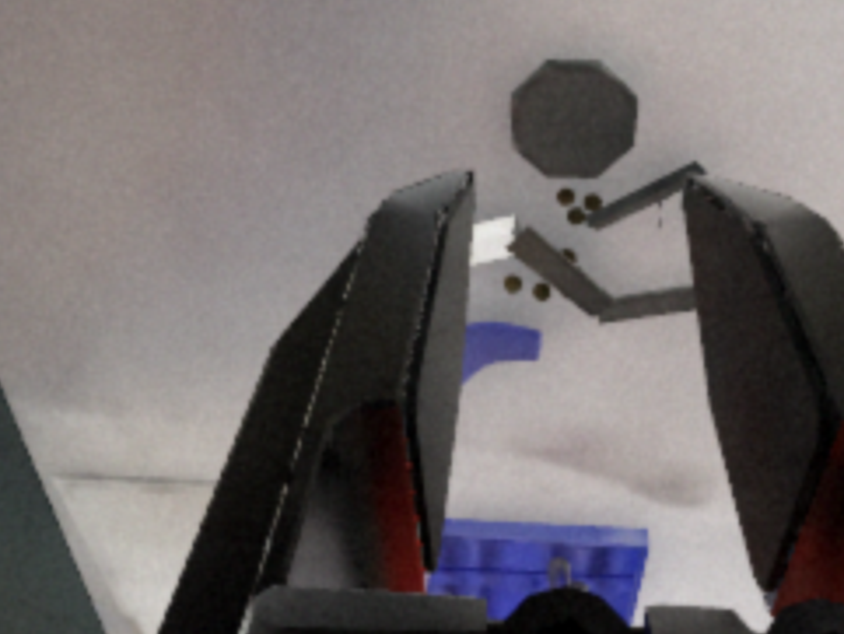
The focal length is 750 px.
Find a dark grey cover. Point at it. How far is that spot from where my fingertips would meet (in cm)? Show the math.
Where the fingertips would meet: pixel (579, 186), depth ≈ 10.7 cm
Dark grey cover: pixel (572, 113), depth ≈ 12.3 cm
Ahead = object depth - fingertip depth = 12.3 - 10.7 = 1.6 cm
Right of the fingertips ≈ 0.1 cm
Down from the fingertips ≈ -1.2 cm
Distance = sqrt(ahead^2 + right^2 + down^2) = sqrt(1.6^2 + 0.1^2 + (-1.2)^2) = 2.0 cm
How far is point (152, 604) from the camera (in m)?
0.222
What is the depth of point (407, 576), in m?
0.071
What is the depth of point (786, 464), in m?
0.064
